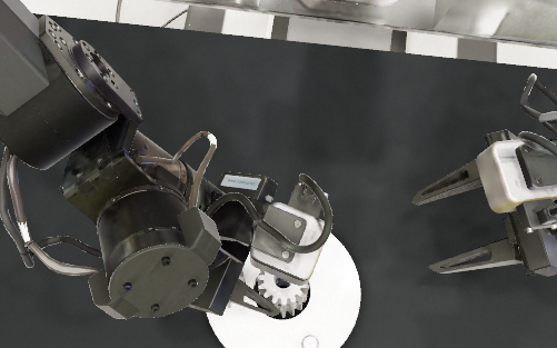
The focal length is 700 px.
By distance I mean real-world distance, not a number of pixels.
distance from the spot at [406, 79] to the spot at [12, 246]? 0.407 metres
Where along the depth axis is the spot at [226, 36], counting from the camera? 0.719 metres
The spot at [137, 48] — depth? 0.714 metres
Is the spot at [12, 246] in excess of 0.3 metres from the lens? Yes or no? yes
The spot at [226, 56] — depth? 0.710 metres
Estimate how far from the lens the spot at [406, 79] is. 0.699 metres
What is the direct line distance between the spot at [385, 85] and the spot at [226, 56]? 0.162 metres
